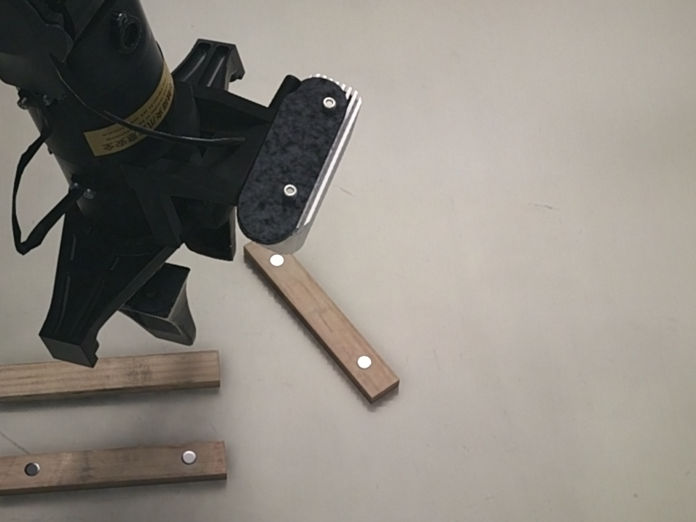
- Find the distance between the wooden stick at 368,377 and the camera.
- 32.0 inches
- How far does the point at 435,485 lie from the point of view of this shot?
- 31.2 inches
- Quick sanity check: the point at 624,418 more than 50 inches out from the camera? Write 1 for yes and 0 for no.
- 0
- Measure the straight-line distance from the wooden stick at 368,377 to the point at 517,307.
- 3.6 inches
- depth of the point at 440,295
- 33.5 inches
